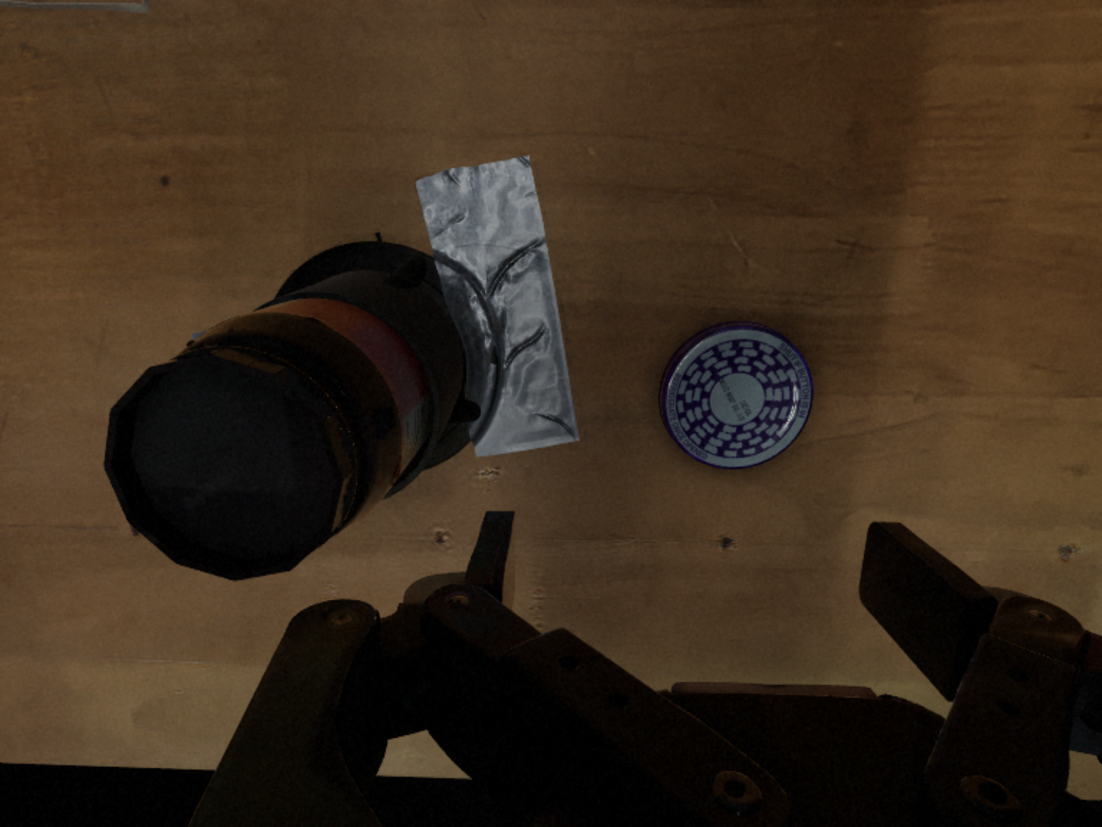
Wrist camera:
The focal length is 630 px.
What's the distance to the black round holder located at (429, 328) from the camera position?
Maybe 23.9 centimetres.
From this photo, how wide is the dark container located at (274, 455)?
Roughly 6.3 centimetres.
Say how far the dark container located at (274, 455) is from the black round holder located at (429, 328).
~9.0 centimetres
